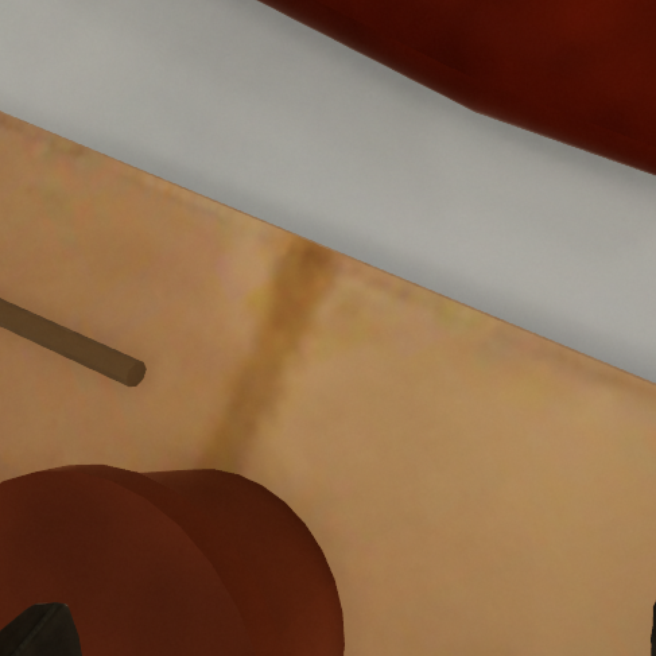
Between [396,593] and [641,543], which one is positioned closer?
[641,543]

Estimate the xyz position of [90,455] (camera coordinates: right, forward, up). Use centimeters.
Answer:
(-8.1, 23.5, -4.4)

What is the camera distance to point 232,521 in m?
0.170

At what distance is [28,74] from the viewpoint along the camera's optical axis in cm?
27.0

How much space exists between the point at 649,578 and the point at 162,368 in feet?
0.511

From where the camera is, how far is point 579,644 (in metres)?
0.170

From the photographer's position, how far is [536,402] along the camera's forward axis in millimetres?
176

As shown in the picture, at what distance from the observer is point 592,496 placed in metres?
0.169

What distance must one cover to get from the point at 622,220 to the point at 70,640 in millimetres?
161

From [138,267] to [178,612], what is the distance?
0.398ft

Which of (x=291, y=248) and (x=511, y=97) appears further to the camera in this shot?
(x=291, y=248)

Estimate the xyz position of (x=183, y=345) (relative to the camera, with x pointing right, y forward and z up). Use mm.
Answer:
(-47, 221, -6)

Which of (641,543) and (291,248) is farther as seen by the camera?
(291,248)

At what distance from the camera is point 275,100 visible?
22.5 cm

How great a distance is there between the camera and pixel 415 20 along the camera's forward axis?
15.9 cm

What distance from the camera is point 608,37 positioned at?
138 mm

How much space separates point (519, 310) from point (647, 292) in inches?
1.36
